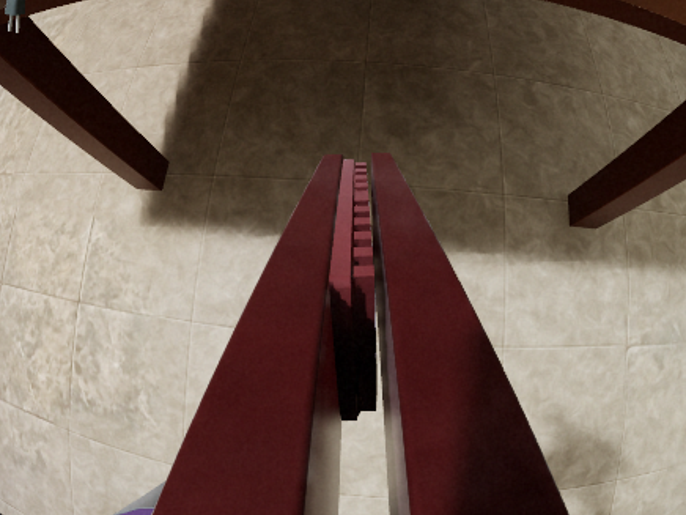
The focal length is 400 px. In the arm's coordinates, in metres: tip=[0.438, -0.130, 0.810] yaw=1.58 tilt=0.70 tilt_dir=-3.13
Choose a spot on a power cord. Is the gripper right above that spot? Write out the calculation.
Power cord: pixel (11, 8)
Where the gripper would land: (363, 323)
Gap right in the image ≈ -0.312 m
Gap up in the image ≈ 0.236 m
Image right, in the arm's axes = (cos(yaw), sin(yaw)) = (cos(1.58), sin(1.58)) = (-0.009, 1.000)
Image up, in the arm's axes = (-sin(yaw), cos(yaw)) = (-1.000, -0.009)
Move = gap right × image right + gap up × image up = -0.312 × (-0.009, 1.000) + 0.236 × (-1.000, -0.009) = (-0.233, -0.314) m
Target = tip + move = (0.438, -0.130) + (-0.233, -0.314) = (0.205, -0.444) m
Distance to move = √((-0.233)² + (-0.314)²) = 0.391 m
Lined up (within 0.02 m)? 0.391 ≥ 0.02, so no
